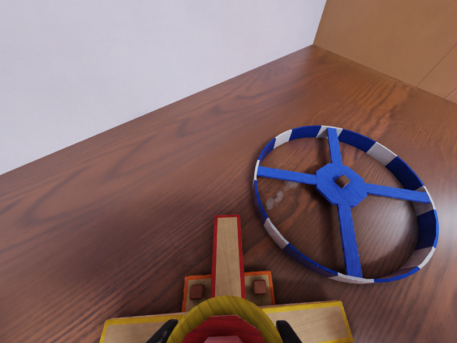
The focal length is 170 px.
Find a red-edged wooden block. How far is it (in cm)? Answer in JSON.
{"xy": [228, 269], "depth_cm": 17.1}
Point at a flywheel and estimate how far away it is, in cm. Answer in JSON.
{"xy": [350, 189], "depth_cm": 24.7}
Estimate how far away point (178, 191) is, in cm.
26.4
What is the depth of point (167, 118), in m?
0.352
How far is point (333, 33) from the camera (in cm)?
52.6
